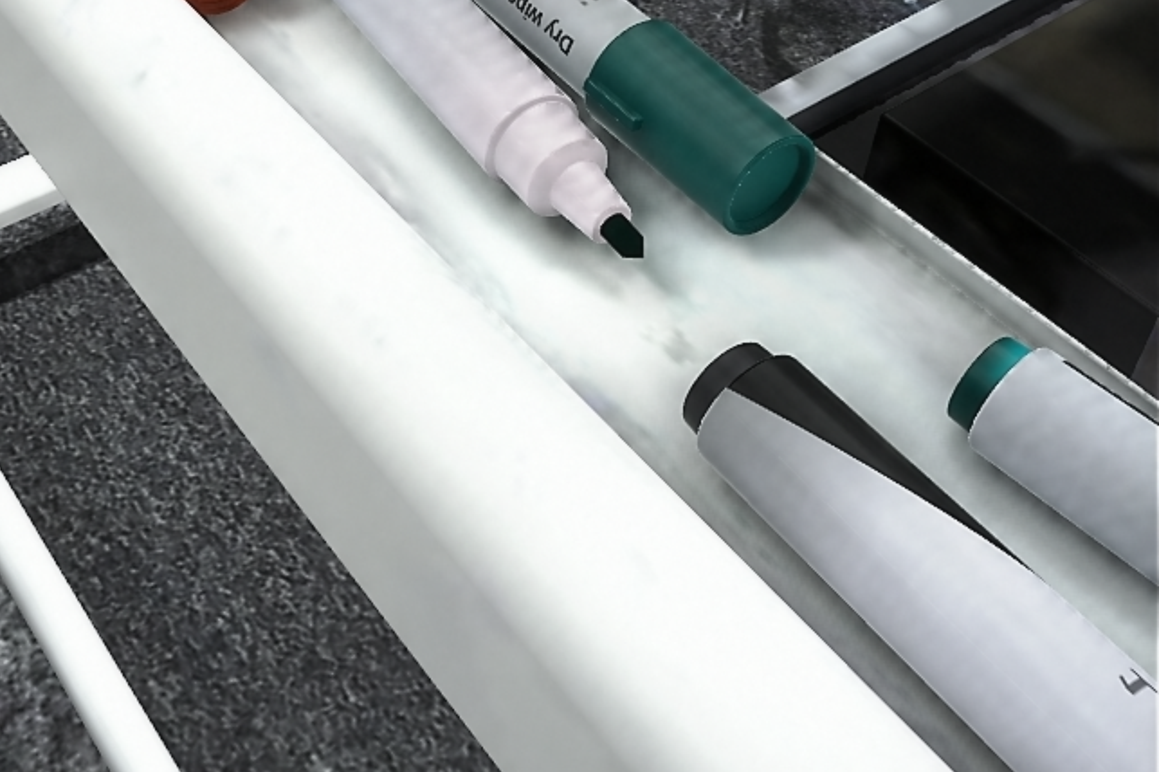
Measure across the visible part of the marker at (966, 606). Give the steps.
Actual span: about 1.7 cm
Opposite edges: (908, 665), (1016, 557)
Apparent span = sqrt((1016 - 908)^2 + (665 - 557)^2) = 153 px
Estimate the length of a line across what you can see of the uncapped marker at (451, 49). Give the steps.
Actual span: about 1.7 cm
Opposite edges: (412, 89), (486, 15)
Apparent span = sqrt((486 - 412)^2 + (89 - 15)^2) = 105 px
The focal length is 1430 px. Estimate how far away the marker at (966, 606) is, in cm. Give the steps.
Distance from the camera = focal length * actual span / apparent span = 1430 * 1.7 / 153 = 15.9 cm
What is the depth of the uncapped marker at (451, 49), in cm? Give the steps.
Distance from the camera = focal length * actual span / apparent span = 1430 * 1.7 / 105 = 23.2 cm
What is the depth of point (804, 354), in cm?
20.5
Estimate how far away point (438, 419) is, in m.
0.168
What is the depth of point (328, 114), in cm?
24.3
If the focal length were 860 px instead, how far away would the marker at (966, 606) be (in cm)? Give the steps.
Distance from the camera = focal length * actual span / apparent span = 860 * 1.7 / 153 = 9.6 cm
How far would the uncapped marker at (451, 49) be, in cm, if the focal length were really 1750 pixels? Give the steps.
Distance from the camera = focal length * actual span / apparent span = 1750 * 1.7 / 105 = 28.3 cm
